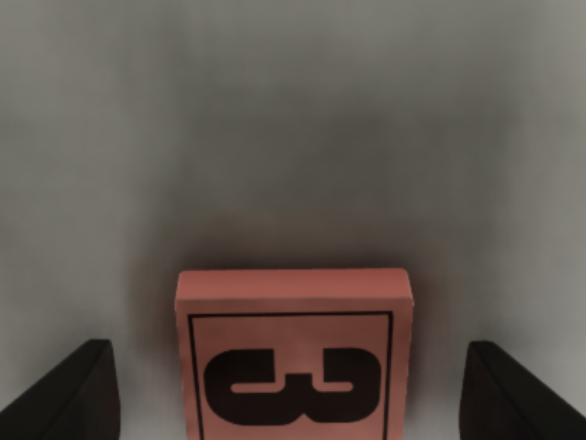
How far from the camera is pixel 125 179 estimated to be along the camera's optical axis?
0.359 feet

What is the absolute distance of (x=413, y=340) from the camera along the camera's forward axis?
0.12 metres

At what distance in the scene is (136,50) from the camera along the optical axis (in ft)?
0.33

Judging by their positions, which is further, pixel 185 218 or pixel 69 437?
pixel 185 218

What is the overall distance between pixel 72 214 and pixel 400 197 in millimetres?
42

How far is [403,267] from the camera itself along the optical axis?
0.12 meters

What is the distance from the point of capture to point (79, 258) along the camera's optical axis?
0.12 metres

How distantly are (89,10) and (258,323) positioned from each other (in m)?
0.04

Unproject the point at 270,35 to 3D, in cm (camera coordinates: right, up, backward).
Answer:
(-0.3, 2.1, -10.0)

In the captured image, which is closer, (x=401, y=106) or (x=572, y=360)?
(x=401, y=106)

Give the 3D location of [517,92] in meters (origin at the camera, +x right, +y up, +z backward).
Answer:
(0.026, 0.015, -0.104)

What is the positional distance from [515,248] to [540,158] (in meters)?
0.01

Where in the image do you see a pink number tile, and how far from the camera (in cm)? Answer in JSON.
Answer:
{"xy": [310, 331], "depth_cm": 11.4}

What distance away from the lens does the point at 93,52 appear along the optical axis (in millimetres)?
101

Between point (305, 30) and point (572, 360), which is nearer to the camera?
point (305, 30)

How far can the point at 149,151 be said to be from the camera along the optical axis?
107 millimetres

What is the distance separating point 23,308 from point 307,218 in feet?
0.13

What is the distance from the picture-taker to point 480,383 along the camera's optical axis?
0.341 feet
